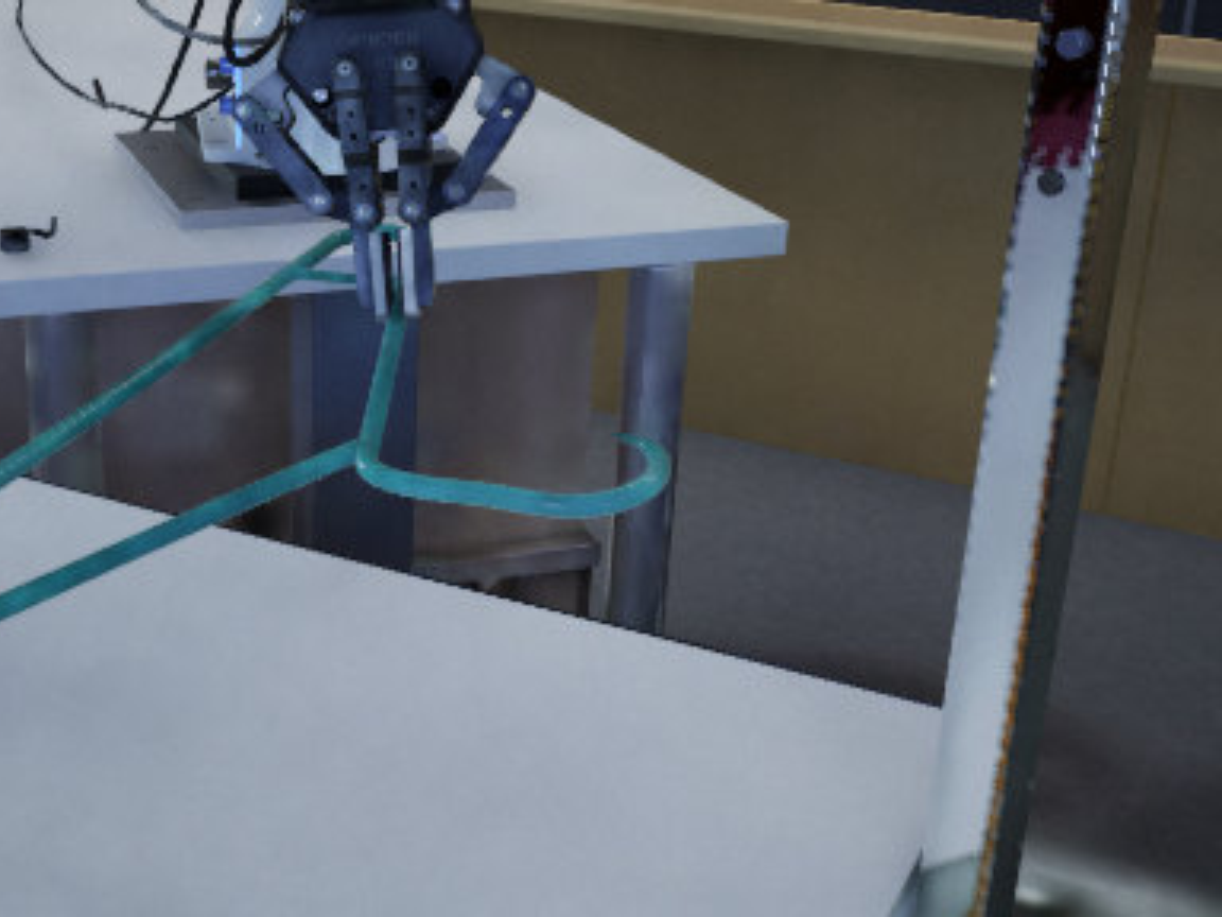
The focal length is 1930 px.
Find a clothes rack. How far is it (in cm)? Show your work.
Position in the image: (1109, 93)
Edges: (980, 450), (1084, 465)
Apparent size = sqrt((1084 - 980)^2 + (465 - 450)^2) = 105 px
Real size: about 3.1 cm
Depth = focal length * real size / apparent size = 1930 * 3.1 / 105 = 57.0 cm
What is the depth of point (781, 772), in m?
0.71
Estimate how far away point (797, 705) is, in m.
0.76
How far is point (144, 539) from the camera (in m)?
0.63
